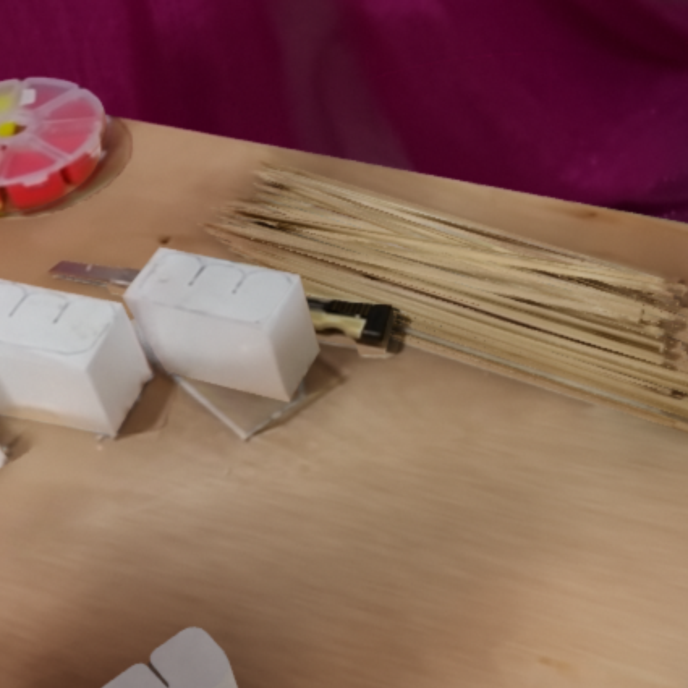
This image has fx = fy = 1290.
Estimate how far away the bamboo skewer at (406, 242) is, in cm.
71.8
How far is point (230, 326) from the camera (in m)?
0.601
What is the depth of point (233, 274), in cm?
62.3
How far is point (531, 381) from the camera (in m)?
0.634
